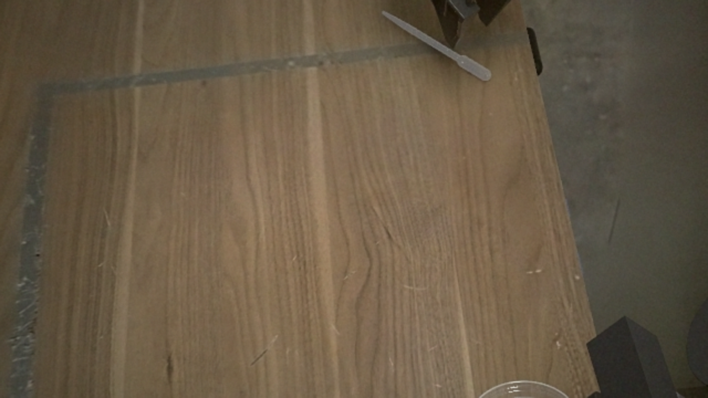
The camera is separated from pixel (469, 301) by 1.4 m.
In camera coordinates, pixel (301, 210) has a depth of 1.5 m.
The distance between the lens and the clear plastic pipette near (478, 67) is 1.6 m.
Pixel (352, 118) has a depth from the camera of 1.6 m.
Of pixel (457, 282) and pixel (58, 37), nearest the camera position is pixel (457, 282).
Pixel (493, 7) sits 1.5 m from the camera.
